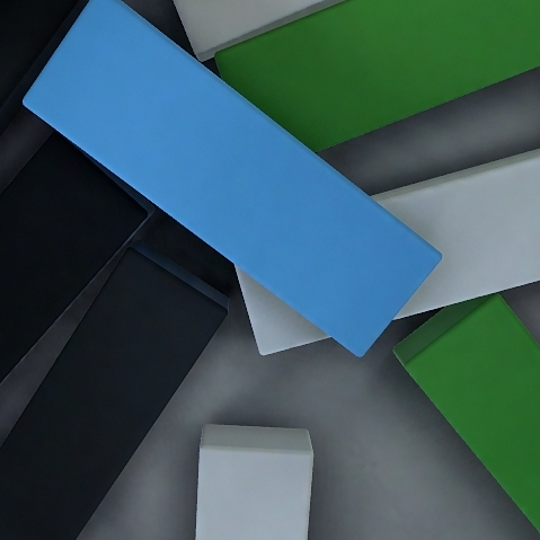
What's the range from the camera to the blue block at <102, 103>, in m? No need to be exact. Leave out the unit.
0.10
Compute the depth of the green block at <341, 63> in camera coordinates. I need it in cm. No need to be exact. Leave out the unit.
11
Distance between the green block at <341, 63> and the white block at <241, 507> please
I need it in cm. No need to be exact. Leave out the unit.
6
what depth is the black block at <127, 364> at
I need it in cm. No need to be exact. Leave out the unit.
11
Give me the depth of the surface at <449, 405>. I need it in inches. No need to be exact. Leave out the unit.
5
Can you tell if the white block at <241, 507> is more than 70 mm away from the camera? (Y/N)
Y
